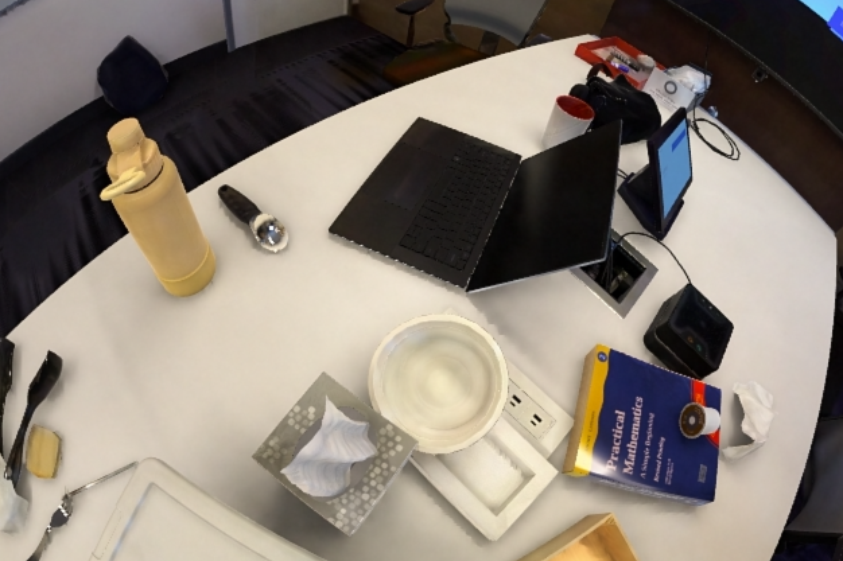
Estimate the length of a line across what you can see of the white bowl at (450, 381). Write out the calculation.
Physical size ≈ 15.4 cm
Edges: (390, 331), (491, 429)
Size in the image = √((491 − 390)² + (429 − 331)²) = 141 px
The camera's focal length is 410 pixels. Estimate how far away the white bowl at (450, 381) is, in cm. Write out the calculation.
Distance = focal length × physical size / size in the image = 410 × 15.4 / 141 = 44.8 cm
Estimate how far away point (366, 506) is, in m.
0.312
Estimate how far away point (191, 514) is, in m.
0.281
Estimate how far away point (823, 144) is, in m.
0.943
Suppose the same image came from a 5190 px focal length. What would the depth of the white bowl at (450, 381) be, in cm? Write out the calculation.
Distance = focal length × physical size / size in the image = 5190 × 15.4 / 141 = 566.9 cm
